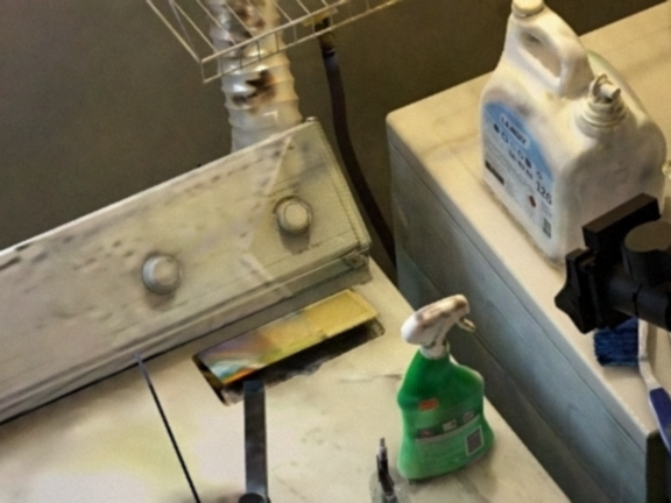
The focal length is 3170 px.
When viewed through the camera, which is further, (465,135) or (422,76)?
(422,76)

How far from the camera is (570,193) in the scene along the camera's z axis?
149.45 inches

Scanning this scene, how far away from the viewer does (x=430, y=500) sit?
374.3 centimetres

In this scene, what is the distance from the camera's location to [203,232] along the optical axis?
392.8 cm

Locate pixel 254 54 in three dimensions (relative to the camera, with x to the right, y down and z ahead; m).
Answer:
(-0.102, -0.250, 4.018)

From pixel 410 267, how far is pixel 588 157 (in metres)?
0.529

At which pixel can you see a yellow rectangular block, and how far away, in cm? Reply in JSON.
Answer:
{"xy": [261, 345], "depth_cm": 391.9}

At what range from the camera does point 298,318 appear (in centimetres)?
395.5

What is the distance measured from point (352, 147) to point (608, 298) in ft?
3.290

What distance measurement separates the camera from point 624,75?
13.554ft

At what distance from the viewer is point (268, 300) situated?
3.980m

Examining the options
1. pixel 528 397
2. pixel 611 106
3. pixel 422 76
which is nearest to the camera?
pixel 611 106

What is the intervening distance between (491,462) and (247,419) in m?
0.487

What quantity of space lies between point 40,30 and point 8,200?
0.272m

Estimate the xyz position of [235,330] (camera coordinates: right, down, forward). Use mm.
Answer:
(-124, 98, 3964)

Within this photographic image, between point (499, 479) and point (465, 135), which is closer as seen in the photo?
point (499, 479)

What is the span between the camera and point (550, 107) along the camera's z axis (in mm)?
3815

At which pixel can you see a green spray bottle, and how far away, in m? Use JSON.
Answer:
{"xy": [454, 426], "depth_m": 3.719}

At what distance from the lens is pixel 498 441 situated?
379.7 cm
